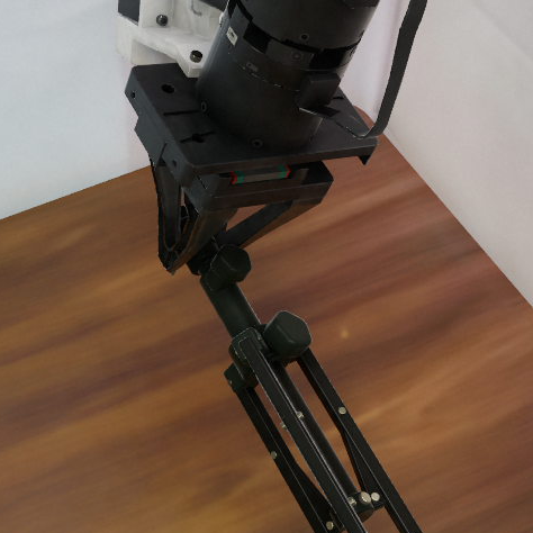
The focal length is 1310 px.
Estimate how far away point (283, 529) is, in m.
0.65
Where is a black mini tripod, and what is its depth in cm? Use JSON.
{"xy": [346, 512], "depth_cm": 54.2}
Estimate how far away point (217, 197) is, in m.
0.56
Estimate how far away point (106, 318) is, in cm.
72.4
